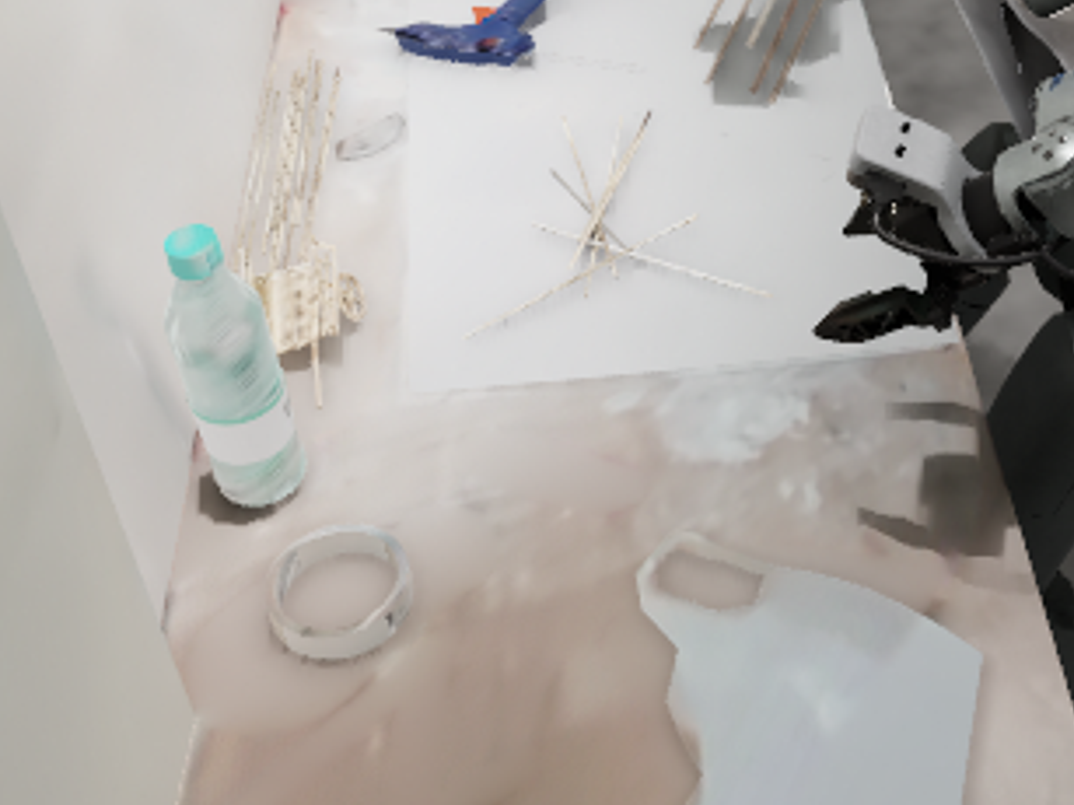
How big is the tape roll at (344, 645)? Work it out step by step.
Real size ≈ 9.1 cm
Edges: (266, 591), (412, 591)
Size in pixels = 412 - 266 = 146 px
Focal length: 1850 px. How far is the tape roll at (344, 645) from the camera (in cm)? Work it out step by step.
Depth = focal length * real size / size in pixels = 1850 * 9.1 / 146 = 115.3 cm
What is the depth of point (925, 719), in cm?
103.9
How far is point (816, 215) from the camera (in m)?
1.42
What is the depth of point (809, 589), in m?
1.12
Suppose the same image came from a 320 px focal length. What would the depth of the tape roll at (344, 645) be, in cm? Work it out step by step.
Depth = focal length * real size / size in pixels = 320 * 9.1 / 146 = 19.9 cm
